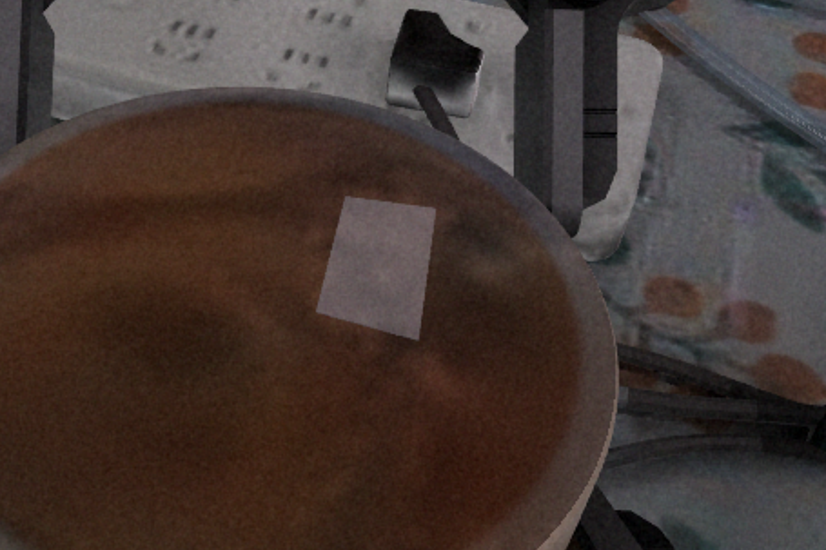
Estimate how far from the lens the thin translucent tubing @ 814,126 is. 400 mm
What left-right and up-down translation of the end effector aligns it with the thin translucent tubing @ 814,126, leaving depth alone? Right by 194 mm / up by 28 mm
